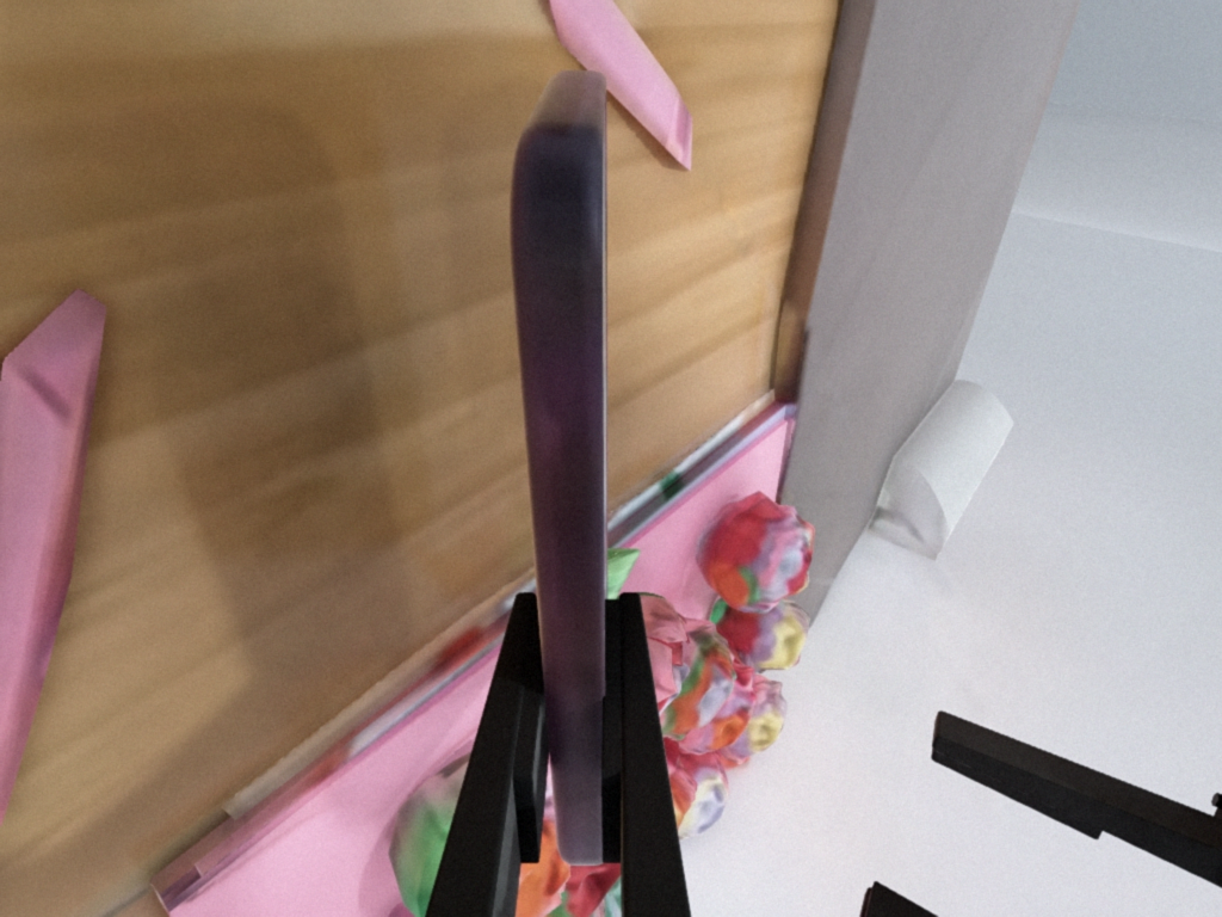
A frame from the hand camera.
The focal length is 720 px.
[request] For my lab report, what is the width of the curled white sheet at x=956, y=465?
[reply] 6.6cm
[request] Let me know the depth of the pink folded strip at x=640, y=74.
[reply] 19.1cm
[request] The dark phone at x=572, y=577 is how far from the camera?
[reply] 10.4cm
